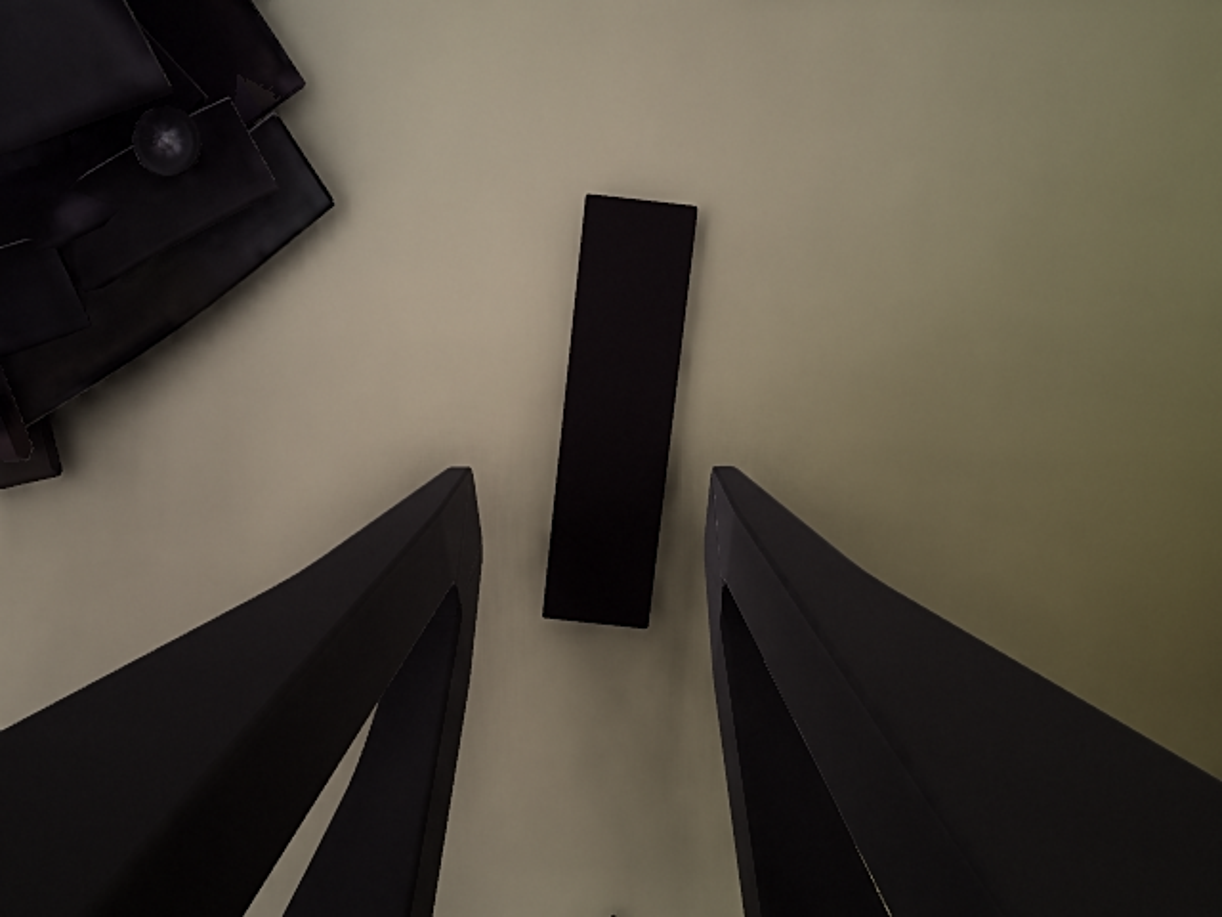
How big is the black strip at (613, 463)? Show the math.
Real size ≈ 5.8 cm
Endpoints: (596, 624), (641, 200)
Size in pixels = √((641 - 596)² + (624 - 200)²) = 426 px
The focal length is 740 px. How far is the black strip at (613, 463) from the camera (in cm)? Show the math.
Distance from the camera = focal length · real size / size in pixels = 740 · 5.8 / 426 = 10.1 cm
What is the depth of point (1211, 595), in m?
0.10
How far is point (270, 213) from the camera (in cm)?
9.6
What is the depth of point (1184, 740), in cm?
10.7
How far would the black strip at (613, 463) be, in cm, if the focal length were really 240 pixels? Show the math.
Distance from the camera = focal length · real size / size in pixels = 240 · 5.8 / 426 = 3.3 cm
